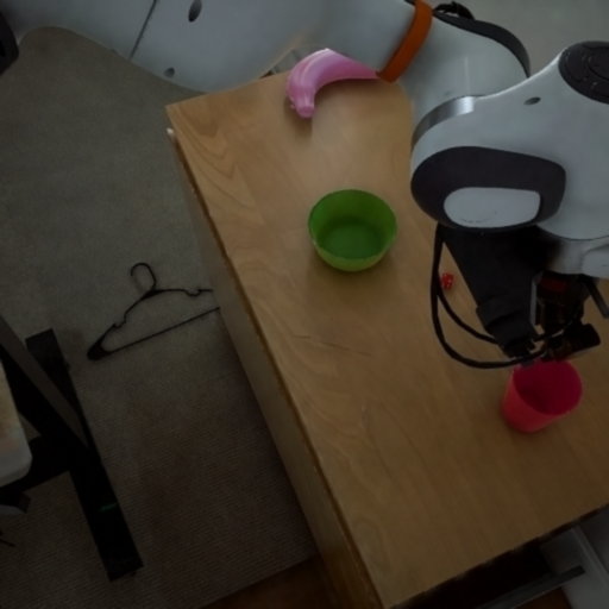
The segment joining the black hanger seen at (98, 355) and pixel (606, 501) has a length of 1.276 m.
The green bowl seen at (363, 234) lies at a distance from pixel (344, 146) of about 0.169 m.
Relative to the camera, the black hanger seen at (98, 355) sits at a depth of 1.691 m.
In this image, the depth of the green bowl seen at (363, 234) is roughly 0.943 m.
Looking at pixel (463, 102) and pixel (174, 232), what sits nearer the lens is pixel (463, 102).
The z-distance from the camera to pixel (157, 358) is 1.694 m.
Checking pixel (344, 146) against pixel (606, 501), the farther from the camera turns out to be pixel (344, 146).
